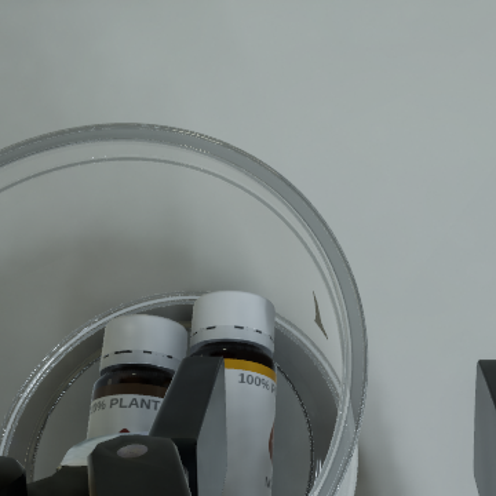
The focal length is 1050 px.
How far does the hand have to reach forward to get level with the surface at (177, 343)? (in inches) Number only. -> 3.4
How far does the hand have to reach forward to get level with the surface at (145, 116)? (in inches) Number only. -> 6.2
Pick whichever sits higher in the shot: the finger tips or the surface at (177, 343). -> the surface at (177, 343)
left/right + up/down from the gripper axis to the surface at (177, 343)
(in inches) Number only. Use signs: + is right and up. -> [-1.7, -0.7]
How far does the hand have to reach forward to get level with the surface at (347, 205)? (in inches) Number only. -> 5.1
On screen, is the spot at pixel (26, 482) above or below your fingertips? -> below
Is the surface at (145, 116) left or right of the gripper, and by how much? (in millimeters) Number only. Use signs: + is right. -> -63
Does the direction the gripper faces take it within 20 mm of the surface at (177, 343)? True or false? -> false
